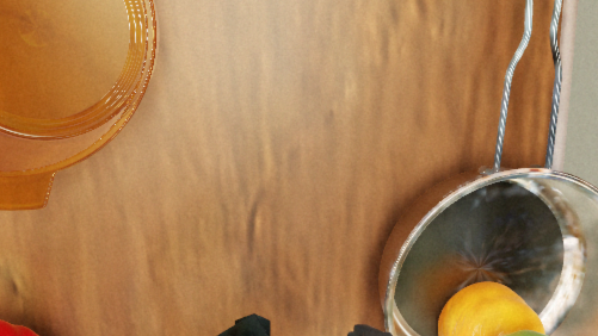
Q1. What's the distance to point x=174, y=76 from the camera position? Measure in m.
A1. 0.191

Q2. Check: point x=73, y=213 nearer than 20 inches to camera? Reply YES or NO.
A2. YES

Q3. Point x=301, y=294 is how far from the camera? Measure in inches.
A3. 8.5

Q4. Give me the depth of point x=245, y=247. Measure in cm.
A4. 20.9

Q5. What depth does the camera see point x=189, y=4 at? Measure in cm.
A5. 18.6

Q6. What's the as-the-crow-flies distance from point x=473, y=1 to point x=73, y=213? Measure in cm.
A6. 16.4

